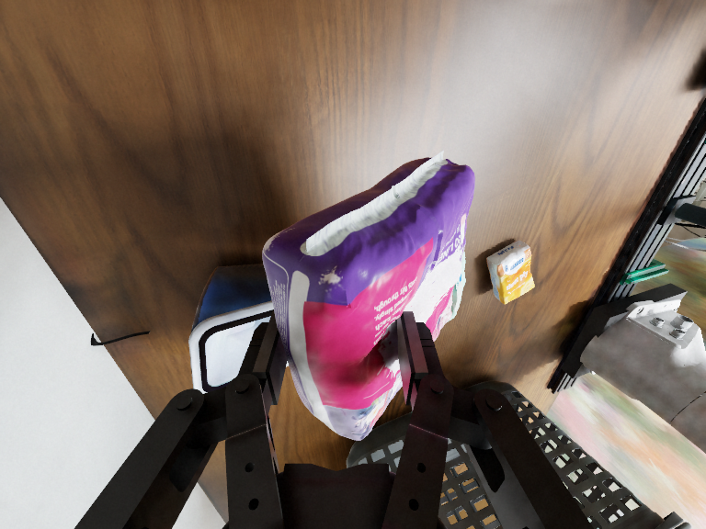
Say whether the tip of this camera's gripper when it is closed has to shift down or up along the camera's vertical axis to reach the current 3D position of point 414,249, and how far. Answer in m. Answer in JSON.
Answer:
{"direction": "up", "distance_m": 0.038}

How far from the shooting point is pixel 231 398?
0.10 metres

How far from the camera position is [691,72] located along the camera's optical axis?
0.35 meters

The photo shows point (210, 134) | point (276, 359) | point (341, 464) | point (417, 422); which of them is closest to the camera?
point (417, 422)

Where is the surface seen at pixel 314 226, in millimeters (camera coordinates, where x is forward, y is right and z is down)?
(118, -15, -15)

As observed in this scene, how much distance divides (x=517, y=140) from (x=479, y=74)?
0.292 feet

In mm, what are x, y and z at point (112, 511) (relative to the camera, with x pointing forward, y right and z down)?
(78, -63, 64)

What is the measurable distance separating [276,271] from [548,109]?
1.167ft

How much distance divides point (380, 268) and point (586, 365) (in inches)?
26.77

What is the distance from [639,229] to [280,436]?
66.2cm

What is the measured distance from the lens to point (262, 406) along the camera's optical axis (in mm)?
102

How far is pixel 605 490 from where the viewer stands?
405 mm

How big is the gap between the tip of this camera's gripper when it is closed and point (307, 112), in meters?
0.18

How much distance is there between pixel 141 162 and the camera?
0.736 ft

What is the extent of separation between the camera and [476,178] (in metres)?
0.33

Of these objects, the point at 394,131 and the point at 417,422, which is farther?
the point at 394,131

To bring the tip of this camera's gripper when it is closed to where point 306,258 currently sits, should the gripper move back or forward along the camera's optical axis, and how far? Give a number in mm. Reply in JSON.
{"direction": "back", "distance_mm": 48}

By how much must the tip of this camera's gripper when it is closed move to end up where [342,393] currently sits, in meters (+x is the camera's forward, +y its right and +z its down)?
(-0.017, 0.000, 0.025)

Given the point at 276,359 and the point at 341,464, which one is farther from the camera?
the point at 341,464

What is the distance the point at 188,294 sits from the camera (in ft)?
0.96

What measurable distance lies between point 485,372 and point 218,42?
627 mm

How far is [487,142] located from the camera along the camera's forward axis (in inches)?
12.36

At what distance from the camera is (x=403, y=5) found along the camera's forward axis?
227 millimetres

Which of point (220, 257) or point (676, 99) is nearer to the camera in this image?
point (220, 257)

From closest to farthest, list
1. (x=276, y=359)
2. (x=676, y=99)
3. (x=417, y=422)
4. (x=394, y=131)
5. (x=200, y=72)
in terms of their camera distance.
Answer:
(x=417, y=422), (x=276, y=359), (x=200, y=72), (x=394, y=131), (x=676, y=99)

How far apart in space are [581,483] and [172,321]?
0.57 m

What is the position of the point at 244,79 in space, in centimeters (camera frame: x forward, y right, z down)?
(21.9, -7.9, -13.6)
